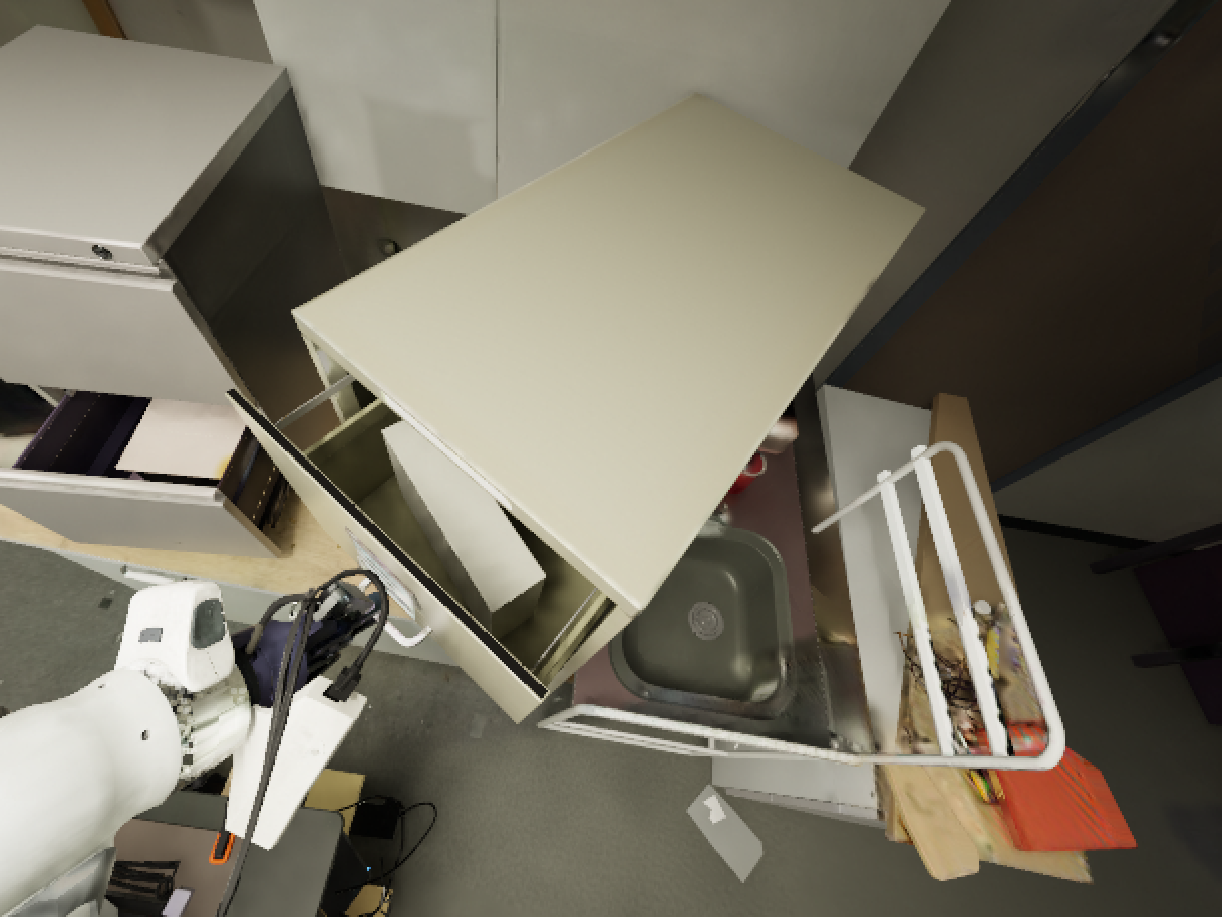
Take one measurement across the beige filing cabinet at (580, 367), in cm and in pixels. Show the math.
True size ≈ 37.8 cm
Edge pixels: (408, 246), (736, 478)
Apparent size = sqrt((736 - 408)^2 + (478 - 246)^2) = 402 px
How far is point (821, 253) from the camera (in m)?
0.595
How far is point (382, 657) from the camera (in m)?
1.759
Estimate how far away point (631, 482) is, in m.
0.391
